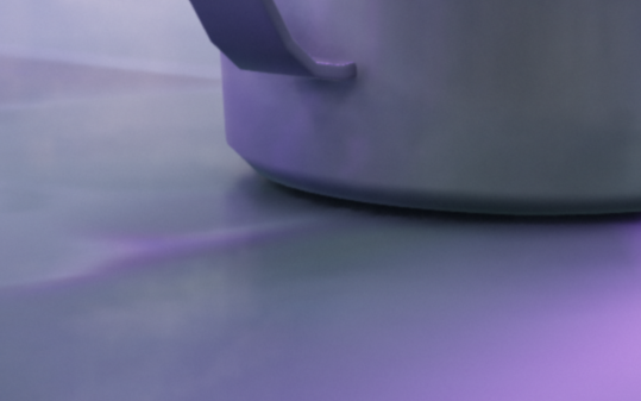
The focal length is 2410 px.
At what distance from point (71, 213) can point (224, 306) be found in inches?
1.94

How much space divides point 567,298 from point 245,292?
3.0 cm

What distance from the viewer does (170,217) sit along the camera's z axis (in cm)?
26.0

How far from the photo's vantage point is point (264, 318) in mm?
213

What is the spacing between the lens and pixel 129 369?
196 millimetres

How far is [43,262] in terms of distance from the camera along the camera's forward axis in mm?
238

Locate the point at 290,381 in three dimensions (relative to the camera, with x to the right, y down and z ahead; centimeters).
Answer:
(-0.2, 1.4, 19.2)

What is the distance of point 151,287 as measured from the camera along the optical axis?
0.742 feet

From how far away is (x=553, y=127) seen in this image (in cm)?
25.0

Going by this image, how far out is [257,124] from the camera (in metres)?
0.269

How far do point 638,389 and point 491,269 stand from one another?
4.6 cm

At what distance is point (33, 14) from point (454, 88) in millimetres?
226

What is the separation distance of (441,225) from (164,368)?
6.4cm

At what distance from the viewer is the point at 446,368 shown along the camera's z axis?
0.195 m

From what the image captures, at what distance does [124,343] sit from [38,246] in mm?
43

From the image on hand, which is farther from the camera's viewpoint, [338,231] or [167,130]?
[167,130]

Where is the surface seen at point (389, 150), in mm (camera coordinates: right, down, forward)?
(7, -5, 255)

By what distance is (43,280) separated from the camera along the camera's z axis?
0.754 ft

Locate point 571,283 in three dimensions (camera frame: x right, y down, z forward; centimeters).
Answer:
(2.3, 0.8, 22.5)
